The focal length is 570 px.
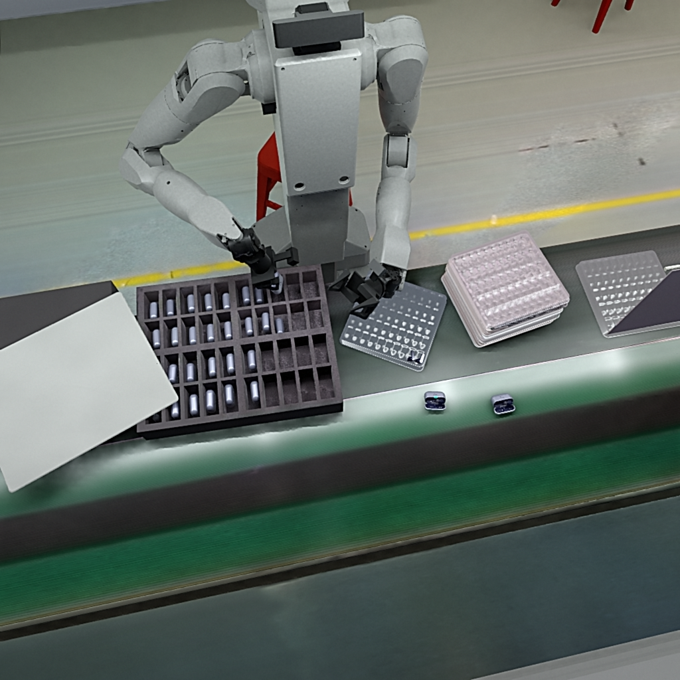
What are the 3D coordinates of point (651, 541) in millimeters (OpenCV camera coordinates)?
(799, 517, 1468)

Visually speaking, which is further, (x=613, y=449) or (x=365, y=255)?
(x=365, y=255)

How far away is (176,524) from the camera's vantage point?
1471mm

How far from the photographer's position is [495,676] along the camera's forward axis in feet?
1.24

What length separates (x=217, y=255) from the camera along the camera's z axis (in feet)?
8.87

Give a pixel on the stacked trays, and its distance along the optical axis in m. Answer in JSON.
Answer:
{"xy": [479, 321], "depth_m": 1.605}

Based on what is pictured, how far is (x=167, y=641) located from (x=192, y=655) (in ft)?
0.22

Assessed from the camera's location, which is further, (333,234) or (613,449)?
(333,234)

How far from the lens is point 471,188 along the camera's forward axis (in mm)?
2888

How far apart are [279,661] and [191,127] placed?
1.30 metres

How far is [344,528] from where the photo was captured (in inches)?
57.93

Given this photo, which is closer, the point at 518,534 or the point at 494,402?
the point at 518,534

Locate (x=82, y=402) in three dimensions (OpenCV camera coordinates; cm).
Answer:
(-68.1, 16.6, 151.1)

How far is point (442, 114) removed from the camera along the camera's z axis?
10.152 ft

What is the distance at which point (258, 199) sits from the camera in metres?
2.58

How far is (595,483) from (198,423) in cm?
106.3

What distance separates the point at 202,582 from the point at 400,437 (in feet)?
2.05

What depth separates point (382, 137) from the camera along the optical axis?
3.02 meters
